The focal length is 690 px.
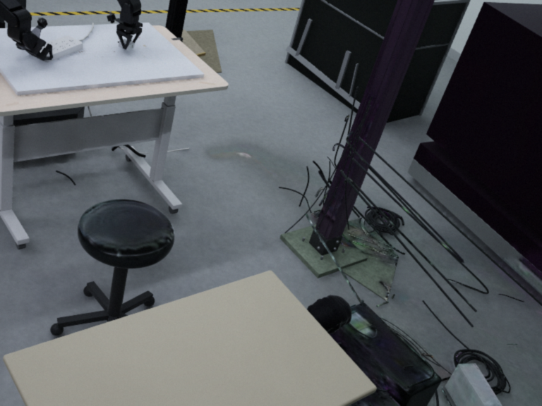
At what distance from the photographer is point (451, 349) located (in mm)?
2989

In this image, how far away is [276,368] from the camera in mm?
1817

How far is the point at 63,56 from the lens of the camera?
272.8 centimetres

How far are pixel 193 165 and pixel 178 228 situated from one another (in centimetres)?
54.0

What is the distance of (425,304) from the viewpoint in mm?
3180

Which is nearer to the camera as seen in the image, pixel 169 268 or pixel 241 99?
pixel 169 268

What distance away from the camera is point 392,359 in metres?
2.344

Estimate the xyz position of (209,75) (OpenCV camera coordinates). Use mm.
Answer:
(-265, -548, 2949)

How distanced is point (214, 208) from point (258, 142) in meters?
0.748

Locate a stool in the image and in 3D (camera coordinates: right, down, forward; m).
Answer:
[128, 242], at (-0.463, 0.130, 2.234)

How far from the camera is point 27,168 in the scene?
3275 millimetres

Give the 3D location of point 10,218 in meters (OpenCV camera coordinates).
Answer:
(-1.086, 0.066, 2.866)

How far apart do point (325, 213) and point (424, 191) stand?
1.181m

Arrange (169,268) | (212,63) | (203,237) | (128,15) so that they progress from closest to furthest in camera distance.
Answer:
(128,15) < (169,268) < (203,237) < (212,63)

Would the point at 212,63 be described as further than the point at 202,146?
Yes

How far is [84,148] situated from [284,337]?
4.868 feet

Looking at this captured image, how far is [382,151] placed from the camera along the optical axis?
14.028 ft

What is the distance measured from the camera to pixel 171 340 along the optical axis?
71.03 inches
